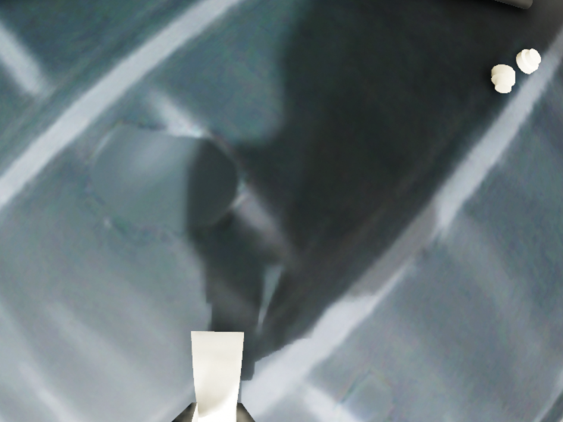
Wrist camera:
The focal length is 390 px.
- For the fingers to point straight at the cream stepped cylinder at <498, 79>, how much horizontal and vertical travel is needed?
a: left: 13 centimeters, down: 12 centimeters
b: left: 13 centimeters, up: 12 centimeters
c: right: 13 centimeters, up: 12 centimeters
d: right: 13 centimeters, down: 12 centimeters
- c: right: 13 centimeters, up: 12 centimeters
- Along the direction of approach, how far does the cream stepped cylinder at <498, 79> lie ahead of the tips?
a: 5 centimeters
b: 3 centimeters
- b: 3 centimeters
